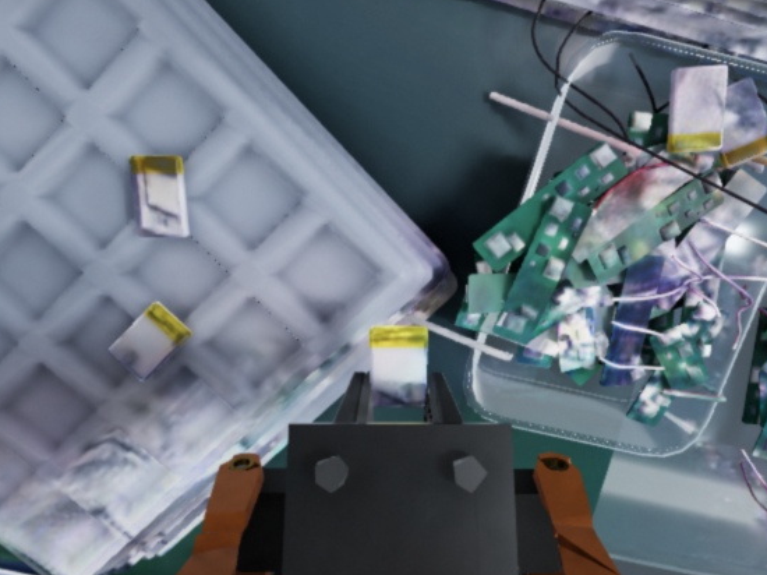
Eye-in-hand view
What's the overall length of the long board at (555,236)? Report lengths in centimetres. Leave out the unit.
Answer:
6.6
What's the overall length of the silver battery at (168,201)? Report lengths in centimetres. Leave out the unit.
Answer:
3.3
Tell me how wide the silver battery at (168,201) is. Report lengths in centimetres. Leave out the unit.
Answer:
2.2
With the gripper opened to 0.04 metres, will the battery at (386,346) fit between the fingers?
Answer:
Yes
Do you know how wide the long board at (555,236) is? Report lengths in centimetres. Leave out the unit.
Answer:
1.7
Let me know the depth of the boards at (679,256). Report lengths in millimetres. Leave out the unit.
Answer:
217
